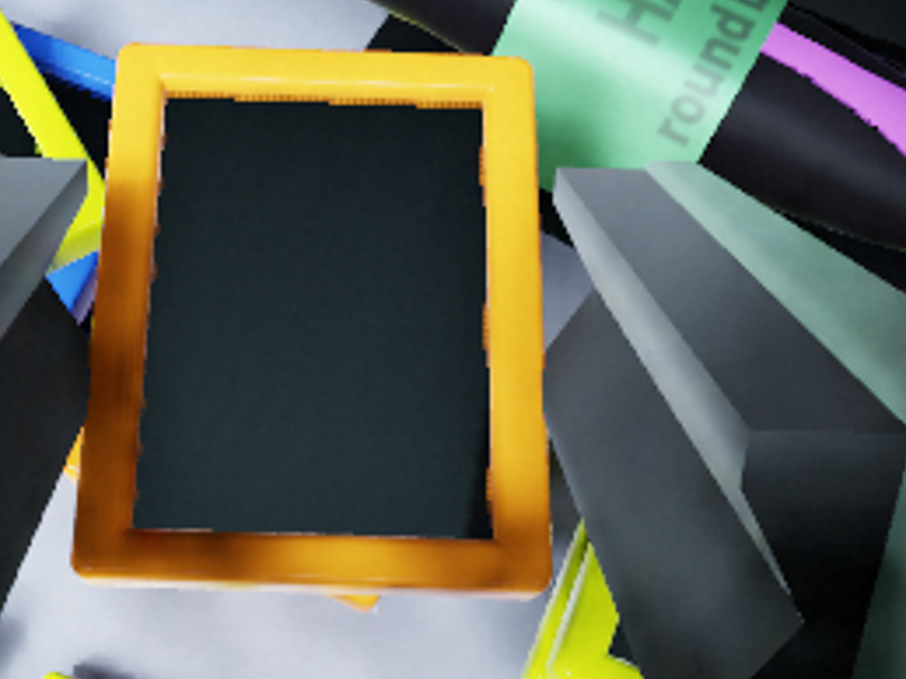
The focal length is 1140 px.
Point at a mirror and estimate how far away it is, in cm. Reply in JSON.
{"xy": [550, 617], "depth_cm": 12.9}
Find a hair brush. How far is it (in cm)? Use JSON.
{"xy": [855, 152], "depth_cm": 13.4}
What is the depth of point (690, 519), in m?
0.070
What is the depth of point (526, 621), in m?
0.135
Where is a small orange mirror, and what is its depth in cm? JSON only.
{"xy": [246, 355], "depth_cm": 10.4}
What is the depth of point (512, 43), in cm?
14.0
